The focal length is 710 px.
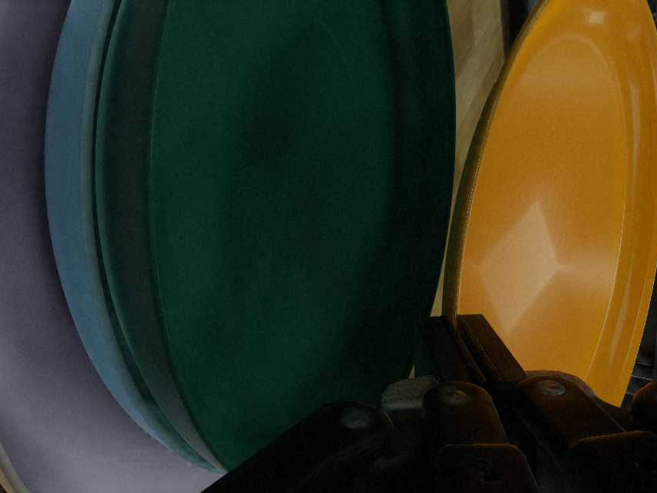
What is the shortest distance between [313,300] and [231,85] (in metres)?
0.081

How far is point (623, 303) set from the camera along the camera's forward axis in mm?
296

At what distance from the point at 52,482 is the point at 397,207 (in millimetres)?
170

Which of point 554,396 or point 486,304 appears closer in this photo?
point 554,396

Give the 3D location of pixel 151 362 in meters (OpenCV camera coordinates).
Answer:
(-0.035, 0.023, 0.142)

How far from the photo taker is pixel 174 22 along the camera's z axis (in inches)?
6.29

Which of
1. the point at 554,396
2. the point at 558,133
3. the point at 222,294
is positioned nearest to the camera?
the point at 554,396

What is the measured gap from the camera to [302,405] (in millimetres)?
235

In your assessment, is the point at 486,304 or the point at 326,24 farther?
the point at 326,24

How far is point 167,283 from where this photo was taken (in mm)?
166

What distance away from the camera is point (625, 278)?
296mm

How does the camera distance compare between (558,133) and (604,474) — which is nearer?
(604,474)

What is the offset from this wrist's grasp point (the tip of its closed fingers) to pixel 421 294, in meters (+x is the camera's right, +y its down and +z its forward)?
(0.008, -0.007, 0.110)

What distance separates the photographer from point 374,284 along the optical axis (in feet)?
0.921

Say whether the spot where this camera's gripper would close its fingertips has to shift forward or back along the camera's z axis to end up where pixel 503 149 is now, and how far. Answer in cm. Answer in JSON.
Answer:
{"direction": "forward", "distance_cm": 2.2}

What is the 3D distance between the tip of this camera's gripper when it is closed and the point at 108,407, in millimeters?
87

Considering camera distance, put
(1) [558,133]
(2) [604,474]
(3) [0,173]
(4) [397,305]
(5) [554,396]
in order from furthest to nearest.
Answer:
1. (4) [397,305]
2. (1) [558,133]
3. (3) [0,173]
4. (5) [554,396]
5. (2) [604,474]

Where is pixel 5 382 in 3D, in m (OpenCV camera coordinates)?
(-0.069, 0.029, 0.151)

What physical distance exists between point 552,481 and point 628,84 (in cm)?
19.3

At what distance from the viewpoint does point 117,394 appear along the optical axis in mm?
159

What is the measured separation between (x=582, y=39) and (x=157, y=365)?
16.8 cm

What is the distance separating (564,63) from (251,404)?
13.8 cm

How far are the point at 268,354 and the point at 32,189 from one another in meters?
0.088

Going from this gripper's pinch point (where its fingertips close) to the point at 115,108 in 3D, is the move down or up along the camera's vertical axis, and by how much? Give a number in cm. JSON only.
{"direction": "up", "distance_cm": 5.1}

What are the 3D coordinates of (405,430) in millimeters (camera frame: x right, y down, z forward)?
(13, 32, 124)

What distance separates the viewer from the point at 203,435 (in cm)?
14.9

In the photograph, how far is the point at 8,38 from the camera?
0.465 feet
